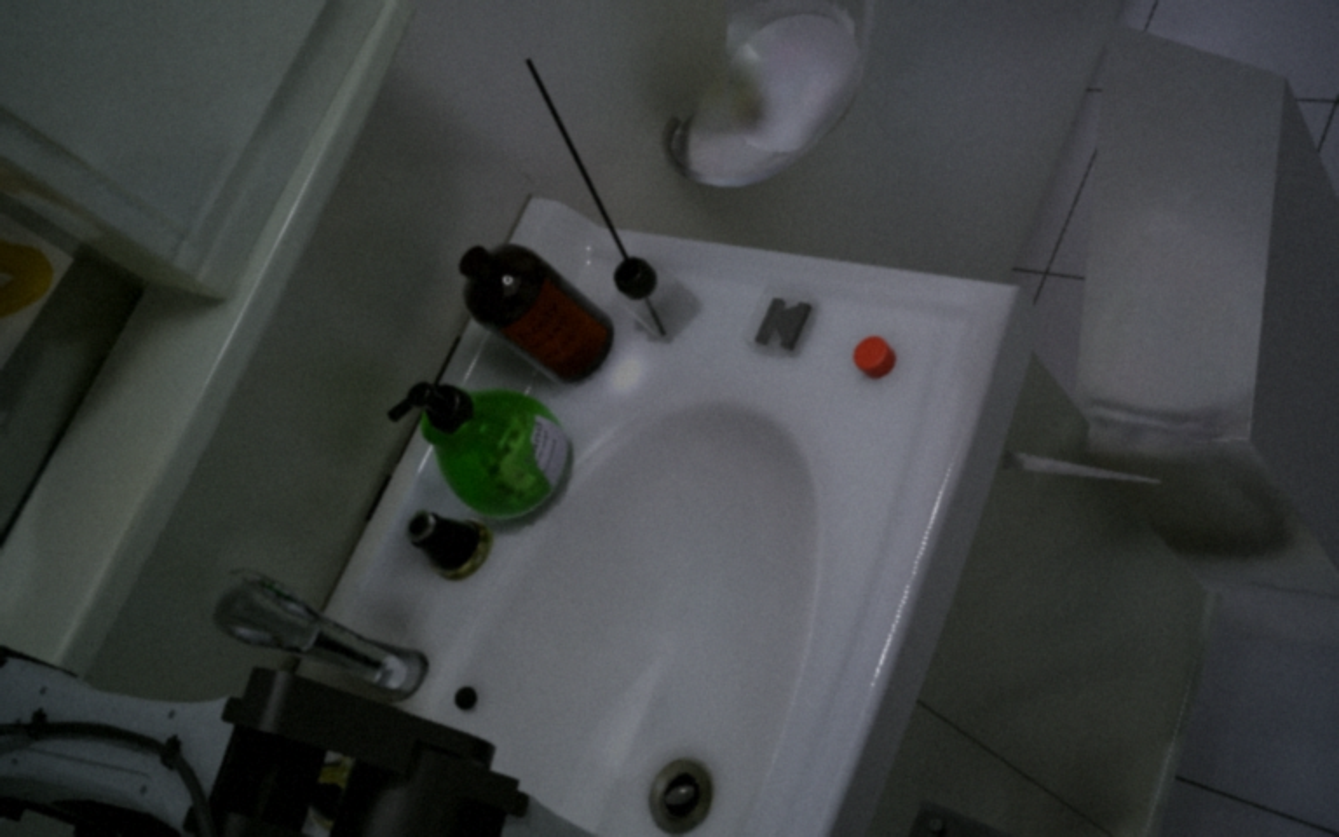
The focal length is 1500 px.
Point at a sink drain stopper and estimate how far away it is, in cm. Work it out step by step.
Pixel: (684, 797)
Endpoints: (664, 831), (700, 760)
Apparent size = √((700 - 664)² + (831 - 760)²) = 80 px
True size ≈ 6.4 cm
Distance = focal length · true size / apparent size = 1500 · 6.4 / 80 = 120.0 cm
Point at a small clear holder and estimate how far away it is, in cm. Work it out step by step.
Pixel: (658, 314)
Endpoints: (619, 263), (685, 324)
Apparent size = √((685 - 619)² + (324 - 263)²) = 90 px
True size ≈ 7.6 cm
Distance = focal length · true size / apparent size = 1500 · 7.6 / 90 = 126.7 cm
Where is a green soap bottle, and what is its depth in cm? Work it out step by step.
Pixel: (494, 431)
Endpoints: (435, 385), (547, 496)
Apparent size = √((547 - 435)² + (496 - 385)²) = 158 px
True size ≈ 13.2 cm
Distance = focal length · true size / apparent size = 1500 · 13.2 / 158 = 125.3 cm
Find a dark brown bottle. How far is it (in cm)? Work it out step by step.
Pixel: (502, 300)
Endpoints: (506, 345), (559, 274)
Apparent size = √((559 - 506)² + (345 - 274)²) = 89 px
True size ≈ 7.4 cm
Distance = focal length · true size / apparent size = 1500 · 7.4 / 89 = 124.7 cm
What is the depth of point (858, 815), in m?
1.011
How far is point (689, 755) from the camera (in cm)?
124.3
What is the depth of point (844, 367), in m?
1.147
